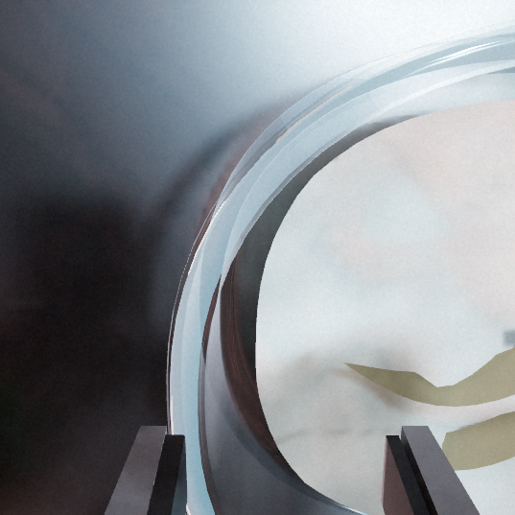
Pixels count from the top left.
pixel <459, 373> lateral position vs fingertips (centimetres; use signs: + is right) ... +4.6
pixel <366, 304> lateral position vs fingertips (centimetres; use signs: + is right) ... +2.2
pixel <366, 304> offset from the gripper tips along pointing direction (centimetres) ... 5.8
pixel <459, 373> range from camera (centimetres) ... 16.3
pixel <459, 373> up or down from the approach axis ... down
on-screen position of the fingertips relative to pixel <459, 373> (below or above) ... below
